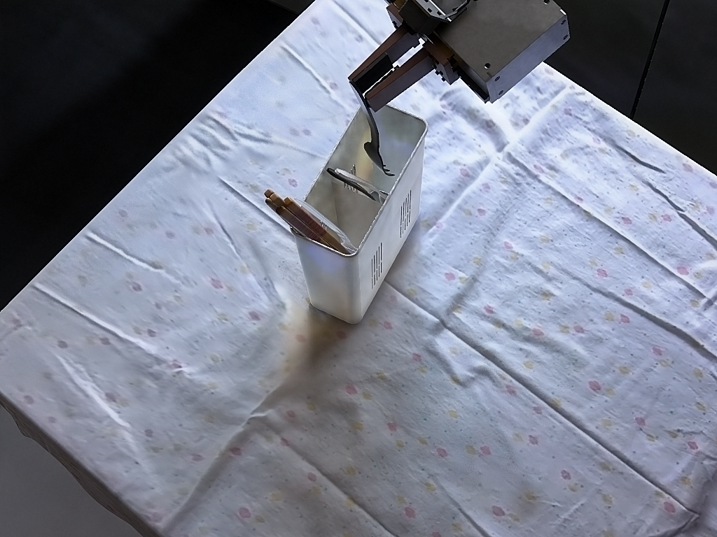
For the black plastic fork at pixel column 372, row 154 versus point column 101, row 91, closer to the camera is the black plastic fork at pixel column 372, row 154.
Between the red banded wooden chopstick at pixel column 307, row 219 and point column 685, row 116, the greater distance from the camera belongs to point column 685, row 116.
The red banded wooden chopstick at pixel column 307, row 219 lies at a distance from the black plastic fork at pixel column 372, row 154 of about 0.1 meters.
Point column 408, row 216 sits 1.2 meters from the camera.
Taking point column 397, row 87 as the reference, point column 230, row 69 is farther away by 1.2 meters.
